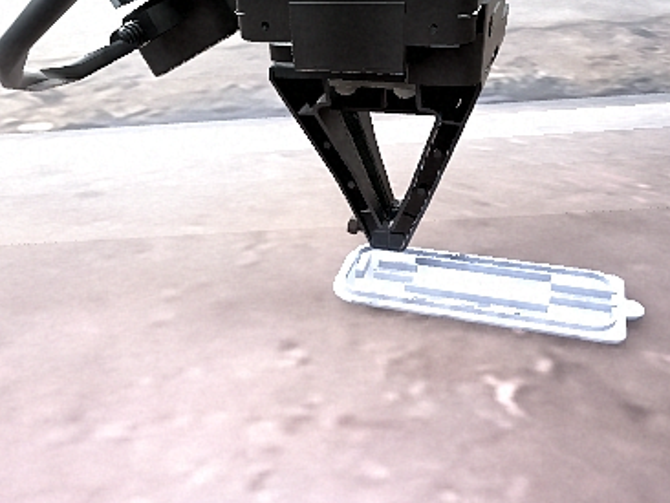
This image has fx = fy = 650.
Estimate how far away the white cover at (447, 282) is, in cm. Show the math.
Physical span ~ 11.8 cm
Edges: (342, 266), (643, 314)
Span in the image = sqrt((643 - 342)**2 + (314 - 266)**2) = 305 px
Distance from the camera = focal length * physical span / span in the image = 650 * 11.8 / 305 = 25.1 cm
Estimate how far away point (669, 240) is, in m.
0.284
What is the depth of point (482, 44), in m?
0.169
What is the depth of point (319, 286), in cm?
27.3
